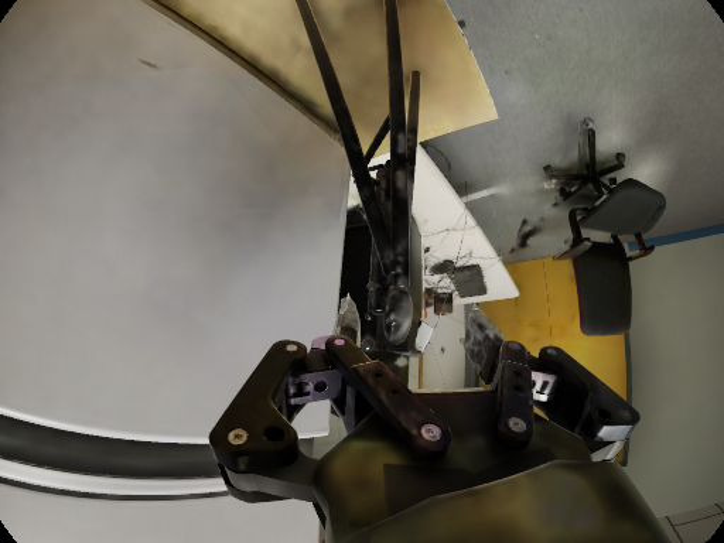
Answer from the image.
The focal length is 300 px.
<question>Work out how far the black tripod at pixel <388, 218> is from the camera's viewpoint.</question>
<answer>Looks like 184 mm.</answer>
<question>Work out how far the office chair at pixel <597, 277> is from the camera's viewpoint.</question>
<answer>Looks like 1209 mm.</answer>
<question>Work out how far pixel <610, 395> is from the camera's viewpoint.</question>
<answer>Looks like 80 mm.</answer>
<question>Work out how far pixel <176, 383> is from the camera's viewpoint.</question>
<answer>Looks like 133 mm.</answer>
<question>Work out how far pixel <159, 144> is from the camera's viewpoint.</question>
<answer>Looks like 140 mm.</answer>
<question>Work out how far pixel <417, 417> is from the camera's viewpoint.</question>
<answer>Looks like 73 mm.</answer>
